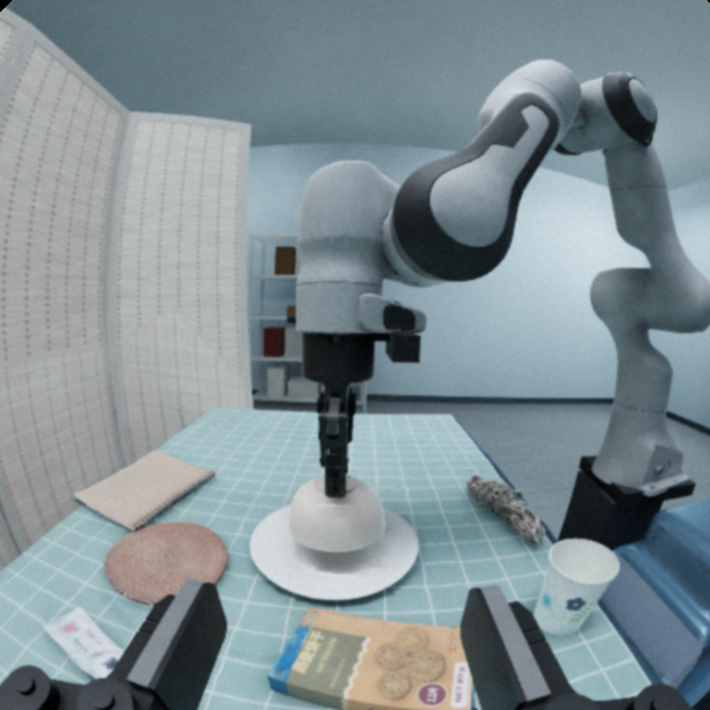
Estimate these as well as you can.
1. What is the distance between the white paper cup at 556,604 and the white toothpaste tube at 106,654, measured point to point?
A) 790 millimeters
B) 3174 millimeters
C) 394 millimeters
D) 1583 millimeters
C) 394 millimeters
2. Estimate the distance between the camera and the white toothpaste tube at 106,654.
A) 233 millimeters
B) 157 millimeters
C) 106 millimeters
B) 157 millimeters
3. From the camera's point of view, is the beige bowl at 347,522 more than 700 millimeters away?
A) Yes
B) No
B) No
4. How far off is the brown spiral notebook at 138,493 from the beige bowl at 347,522?
A) 351 millimeters
B) 676 millimeters
A) 351 millimeters
5. Any idea how far the point at 24,499 is from the point at 373,450?
A) 791 millimeters
B) 366 millimeters
C) 1710 millimeters
D) 3699 millimeters
A) 791 millimeters
6. Is the separation between the brown spiral notebook at 138,493 and the camera under 300 millimeters?
A) No
B) Yes
A) No
7. Less than 400 millimeters between the lens and the white paper cup at 556,604?
A) No
B) Yes
B) Yes
